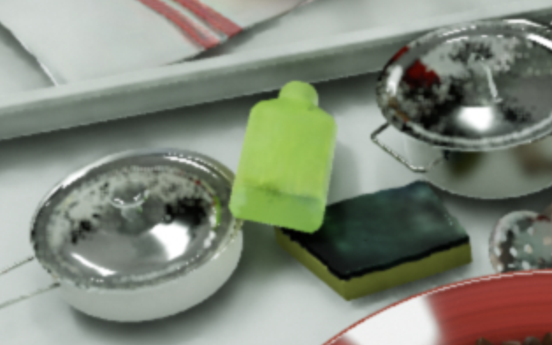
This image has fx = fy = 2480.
Checking: how far is the spot at pixel (20, 291) from my camera right now (m)? Round it. Reply in plain English.
Close to 1.15 metres.
If I'm looking through this camera, how far away is the round metal kitchenware at (92, 222) (m)? Round it. Reply in plain English.
Its depth is about 1.13 metres.
Report the depth value at the spot at pixel (65, 344). Answer in m. Round it. Reply in plain English.
Close to 1.12 metres.
